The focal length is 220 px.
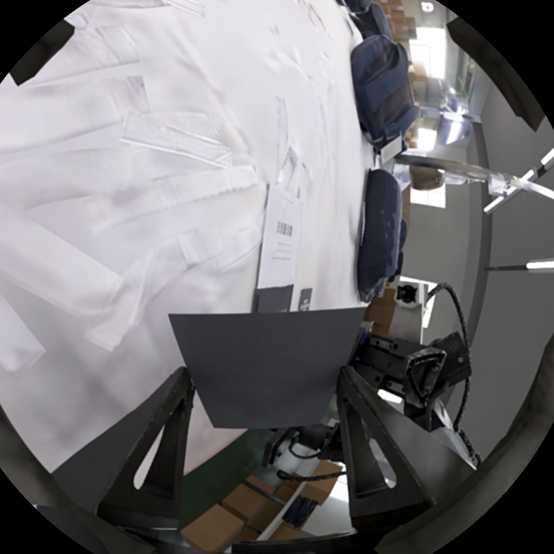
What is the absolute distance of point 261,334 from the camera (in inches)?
3.14

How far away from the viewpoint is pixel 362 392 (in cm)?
7.2

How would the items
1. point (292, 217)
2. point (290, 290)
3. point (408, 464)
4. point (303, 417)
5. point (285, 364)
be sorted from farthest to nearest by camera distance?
point (290, 290) > point (292, 217) > point (303, 417) > point (285, 364) > point (408, 464)

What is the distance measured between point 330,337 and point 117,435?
3.20 inches

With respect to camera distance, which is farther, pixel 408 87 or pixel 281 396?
pixel 408 87

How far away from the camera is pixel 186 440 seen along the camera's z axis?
74mm

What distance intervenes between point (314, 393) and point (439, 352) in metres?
0.159

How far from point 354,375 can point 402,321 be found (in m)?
0.210

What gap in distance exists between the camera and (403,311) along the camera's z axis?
0.820 ft

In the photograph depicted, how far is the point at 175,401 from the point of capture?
7.0cm

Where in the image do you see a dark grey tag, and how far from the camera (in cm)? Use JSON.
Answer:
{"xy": [300, 376], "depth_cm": 9.5}

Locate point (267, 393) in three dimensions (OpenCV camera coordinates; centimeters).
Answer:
(-0.4, 5.8, 10.1)

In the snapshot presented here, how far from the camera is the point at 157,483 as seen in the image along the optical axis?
55 mm

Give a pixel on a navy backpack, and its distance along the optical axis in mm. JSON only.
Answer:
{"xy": [385, 251], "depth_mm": 543}

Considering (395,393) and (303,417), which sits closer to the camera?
(303,417)

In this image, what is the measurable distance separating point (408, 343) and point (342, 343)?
0.626 feet

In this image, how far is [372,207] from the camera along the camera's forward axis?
22.15 inches

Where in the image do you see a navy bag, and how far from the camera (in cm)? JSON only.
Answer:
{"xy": [396, 113], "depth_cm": 51.1}

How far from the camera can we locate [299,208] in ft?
0.798

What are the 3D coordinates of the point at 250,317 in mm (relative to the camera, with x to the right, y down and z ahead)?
(-9, 14, 76)
